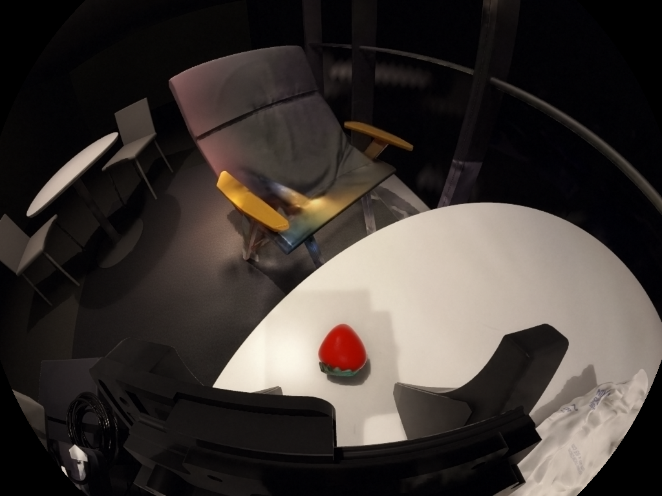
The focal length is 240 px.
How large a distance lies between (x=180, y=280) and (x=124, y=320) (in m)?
0.447

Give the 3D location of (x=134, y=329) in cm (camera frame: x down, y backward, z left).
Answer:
(43.7, -94.0, 106.1)

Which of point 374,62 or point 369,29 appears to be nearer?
point 369,29

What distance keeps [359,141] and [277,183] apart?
1.090 m

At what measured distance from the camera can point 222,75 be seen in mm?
691

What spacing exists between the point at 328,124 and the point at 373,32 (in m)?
0.891

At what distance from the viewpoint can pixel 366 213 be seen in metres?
1.170

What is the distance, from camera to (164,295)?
1084 millimetres

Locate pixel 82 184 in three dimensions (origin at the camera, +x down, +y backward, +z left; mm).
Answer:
(-419, -932, 1634)

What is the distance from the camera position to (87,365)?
39.6 centimetres

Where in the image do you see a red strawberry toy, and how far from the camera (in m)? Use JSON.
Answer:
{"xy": [345, 358], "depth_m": 0.190}

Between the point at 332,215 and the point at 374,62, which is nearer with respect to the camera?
the point at 332,215

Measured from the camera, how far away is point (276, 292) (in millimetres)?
1105

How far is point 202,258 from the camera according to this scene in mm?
1247

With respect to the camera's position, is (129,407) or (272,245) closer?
(129,407)

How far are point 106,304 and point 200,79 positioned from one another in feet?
4.609

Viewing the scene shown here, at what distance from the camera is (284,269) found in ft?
3.909

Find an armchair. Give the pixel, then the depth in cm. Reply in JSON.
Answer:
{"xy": [284, 135], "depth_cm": 96.8}

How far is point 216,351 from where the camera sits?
0.910 meters
